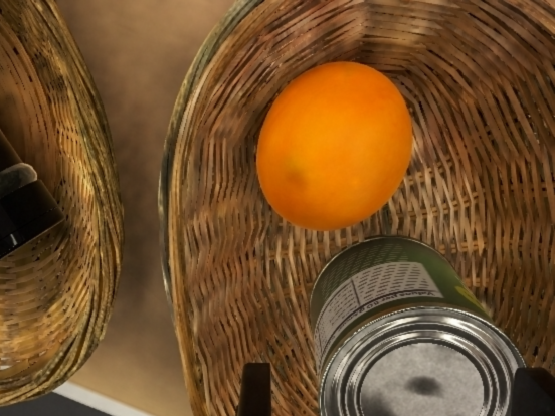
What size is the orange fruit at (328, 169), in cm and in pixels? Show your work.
True size: about 5.8 cm
Opposite edges: (313, 231), (355, 63)
Size in the image = sqrt((355 - 313)^2 + (231 - 63)^2) = 173 px
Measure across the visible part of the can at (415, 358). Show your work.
True size: about 6.3 cm
Opposite edges: (316, 368), (517, 348)
Size in the image = sqrt((517 - 316)^2 + (368 - 348)^2) = 202 px
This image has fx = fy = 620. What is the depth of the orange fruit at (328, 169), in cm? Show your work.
Distance from the camera = focal length * true size / size in the image = 620 * 5.8 / 173 = 20.8 cm
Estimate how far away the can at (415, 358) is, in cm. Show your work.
Distance from the camera = focal length * true size / size in the image = 620 * 6.3 / 202 = 19.3 cm
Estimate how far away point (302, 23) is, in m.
0.202
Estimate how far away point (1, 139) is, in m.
0.254
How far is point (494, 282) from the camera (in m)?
0.265
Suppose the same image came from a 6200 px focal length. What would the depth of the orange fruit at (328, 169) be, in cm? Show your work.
Distance from the camera = focal length * true size / size in the image = 6200 * 5.8 / 173 = 207.9 cm
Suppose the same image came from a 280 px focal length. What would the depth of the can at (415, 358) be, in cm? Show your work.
Distance from the camera = focal length * true size / size in the image = 280 * 6.3 / 202 = 8.7 cm
